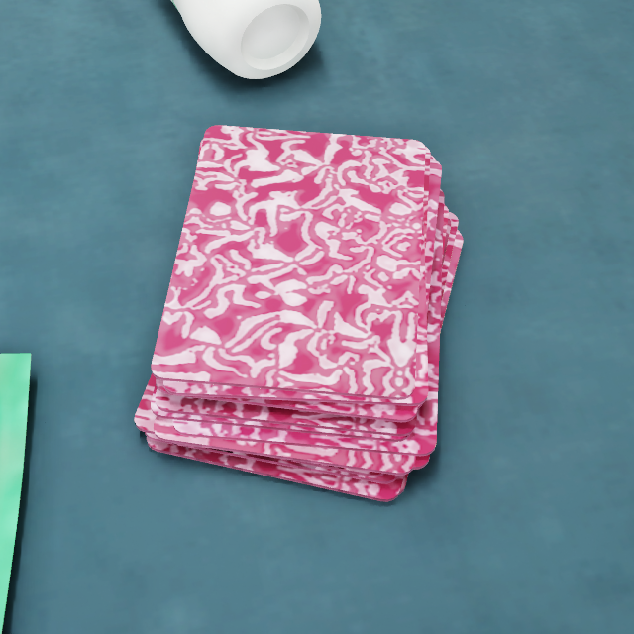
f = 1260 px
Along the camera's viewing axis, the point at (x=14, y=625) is 9.8 inches out.
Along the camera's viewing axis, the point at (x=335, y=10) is 15.5 inches out.
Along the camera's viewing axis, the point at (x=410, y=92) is 14.4 inches out.
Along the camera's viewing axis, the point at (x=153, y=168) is 13.5 inches out.
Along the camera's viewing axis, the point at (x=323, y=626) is 9.9 inches out.
